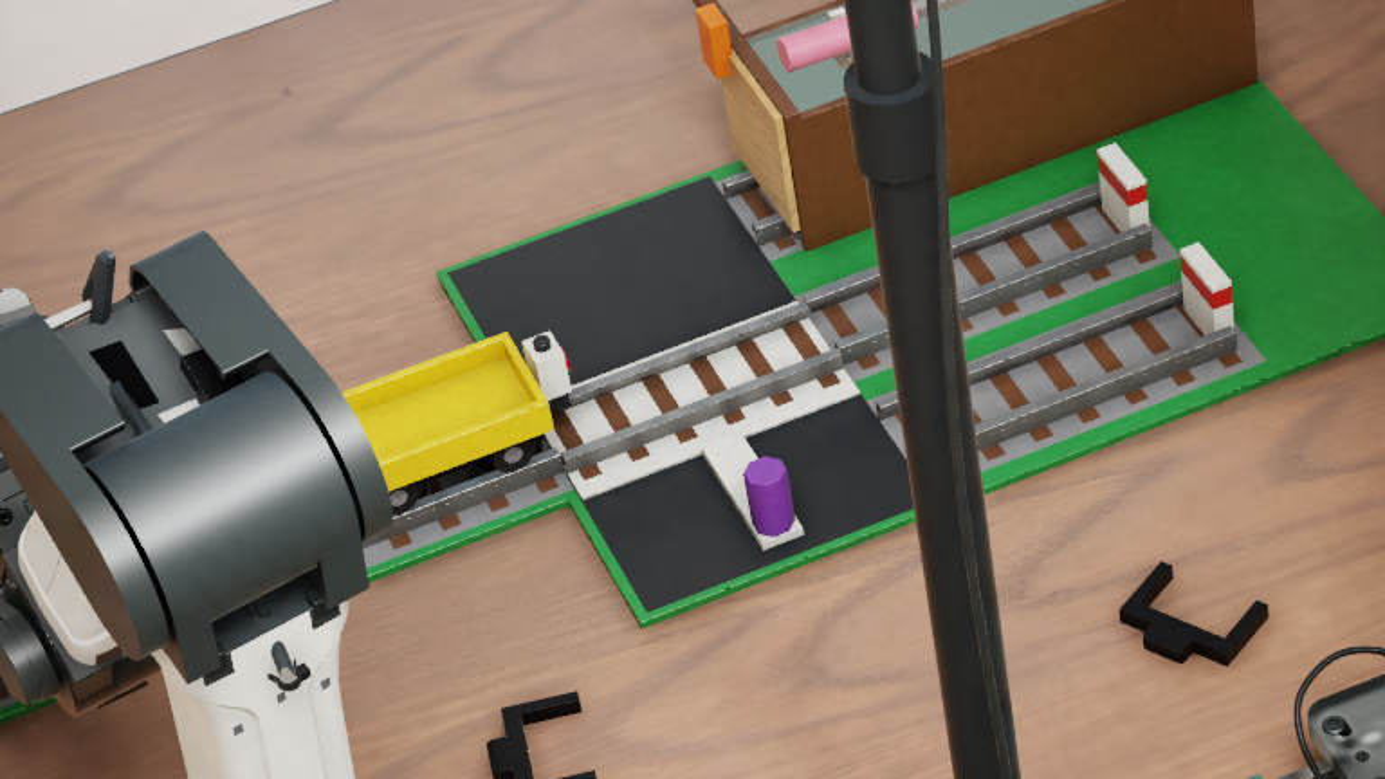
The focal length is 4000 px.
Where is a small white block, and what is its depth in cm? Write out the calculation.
Pixel: (552, 365)
Opposite edges: (537, 335), (560, 396)
Size in pixels = √((560 − 537)² + (396 − 335)²) = 65 px
Physical size ≈ 3.1 cm
Depth = focal length × physical size ÷ size in pixels = 4000 × 3.1 ÷ 65 = 190.8 cm
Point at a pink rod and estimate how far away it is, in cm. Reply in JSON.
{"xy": [830, 38], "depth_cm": 187.2}
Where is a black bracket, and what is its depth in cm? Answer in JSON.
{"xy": [1135, 612], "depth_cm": 171.5}
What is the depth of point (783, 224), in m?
1.932
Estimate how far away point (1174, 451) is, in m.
1.797
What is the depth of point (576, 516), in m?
1.817
